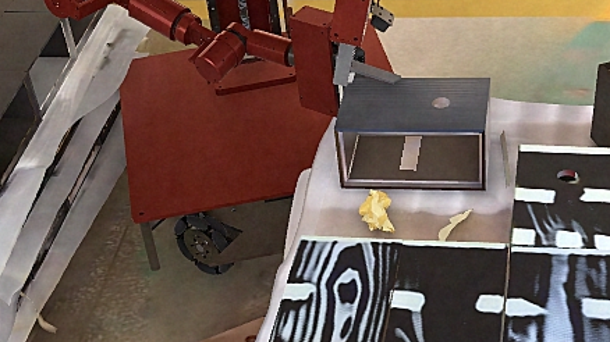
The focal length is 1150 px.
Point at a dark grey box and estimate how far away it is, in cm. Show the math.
Location: (380, 106)
Edges: (334, 134), (490, 134)
Size in the image = 490 - 334 = 156 px
True size ≈ 22.4 cm
Distance from the camera = focal length × true size / size in the image = 1150 × 22.4 / 156 = 165.1 cm
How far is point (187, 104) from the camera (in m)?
2.35
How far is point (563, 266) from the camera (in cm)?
140.8
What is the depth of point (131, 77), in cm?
245.1
